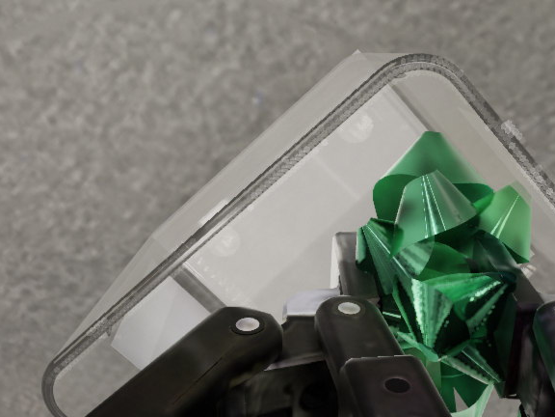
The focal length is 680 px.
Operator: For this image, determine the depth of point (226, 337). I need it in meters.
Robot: 0.114m
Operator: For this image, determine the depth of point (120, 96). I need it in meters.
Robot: 0.190m
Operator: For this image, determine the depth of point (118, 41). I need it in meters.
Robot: 0.185m
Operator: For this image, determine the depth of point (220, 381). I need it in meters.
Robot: 0.104m
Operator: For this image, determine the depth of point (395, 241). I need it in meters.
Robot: 0.138m
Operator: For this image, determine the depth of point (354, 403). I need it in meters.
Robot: 0.095m
